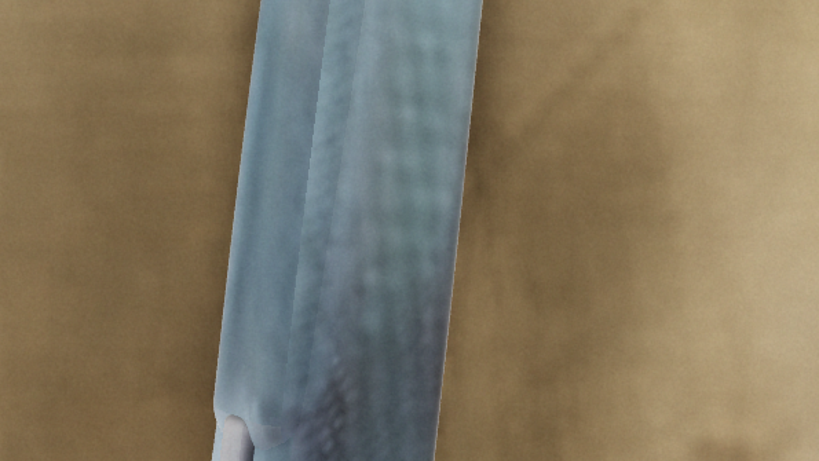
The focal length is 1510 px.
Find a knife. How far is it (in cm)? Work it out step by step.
Location: (350, 300)
Edge pixels: (232, 223), (456, 247)
Size in the image = √((456 − 232)² + (247 − 223)²) = 225 px
Actual size ≈ 2.2 cm
Distance from the camera = focal length × actual size / size in the image = 1510 × 2.2 / 225 = 14.8 cm
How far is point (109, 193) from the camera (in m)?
0.173
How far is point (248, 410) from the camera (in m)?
0.138
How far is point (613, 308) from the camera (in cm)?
17.6
